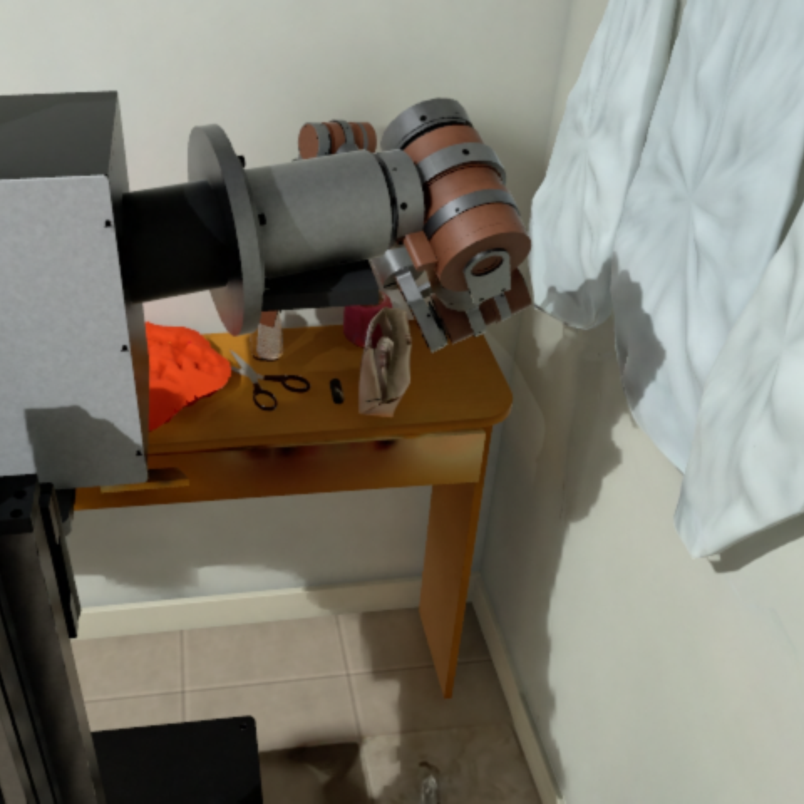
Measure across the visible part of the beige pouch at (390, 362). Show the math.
Actual size ≈ 7.6 cm
Edge pixels: (362, 360), (410, 364)
Size in the image = √((410 - 362)² + (364 - 360)²) = 48 px
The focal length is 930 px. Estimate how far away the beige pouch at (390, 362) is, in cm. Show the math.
Distance = focal length × actual size / size in the image = 930 × 7.6 / 48 = 147.2 cm
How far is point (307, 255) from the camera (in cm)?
77.3
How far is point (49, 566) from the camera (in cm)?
70.9
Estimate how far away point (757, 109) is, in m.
0.863
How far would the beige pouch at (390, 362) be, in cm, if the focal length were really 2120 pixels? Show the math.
Distance = focal length × actual size / size in the image = 2120 × 7.6 / 48 = 335.7 cm
